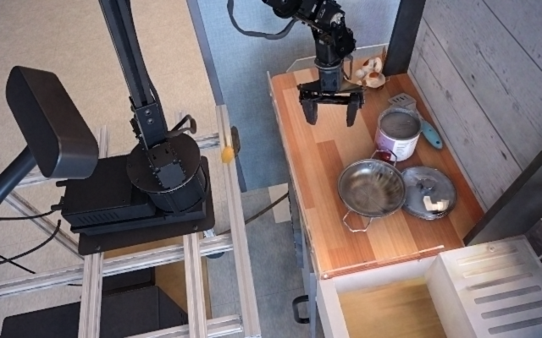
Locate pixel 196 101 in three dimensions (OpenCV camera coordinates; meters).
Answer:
(-0.268, -0.244, 1.459)

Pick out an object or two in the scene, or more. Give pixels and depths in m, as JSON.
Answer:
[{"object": "silver metal pan", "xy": [388, 186], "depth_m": 0.594}, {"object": "silver metal pot lid", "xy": [440, 196], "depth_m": 0.570}, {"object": "can", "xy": [393, 131], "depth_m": 0.596}]

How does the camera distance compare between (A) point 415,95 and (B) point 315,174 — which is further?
(A) point 415,95

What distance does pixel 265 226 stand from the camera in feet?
3.808

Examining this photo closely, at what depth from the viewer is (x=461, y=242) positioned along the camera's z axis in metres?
0.543

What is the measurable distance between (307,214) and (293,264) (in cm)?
53.9

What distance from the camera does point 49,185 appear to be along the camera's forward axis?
51.55 inches

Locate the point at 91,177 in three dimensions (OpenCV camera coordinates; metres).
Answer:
(-0.254, 0.011, 0.571)

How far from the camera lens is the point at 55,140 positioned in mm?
215

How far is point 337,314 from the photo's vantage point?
0.516 metres

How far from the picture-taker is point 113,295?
0.634 meters

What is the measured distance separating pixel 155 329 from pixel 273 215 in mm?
612

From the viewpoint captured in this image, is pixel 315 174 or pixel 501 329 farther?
pixel 315 174

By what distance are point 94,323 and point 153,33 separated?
143.3 cm

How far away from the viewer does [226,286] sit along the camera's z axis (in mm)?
1073

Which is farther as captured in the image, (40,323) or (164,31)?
(164,31)

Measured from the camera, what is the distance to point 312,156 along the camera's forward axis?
0.642m

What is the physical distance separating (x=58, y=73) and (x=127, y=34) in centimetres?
145.4
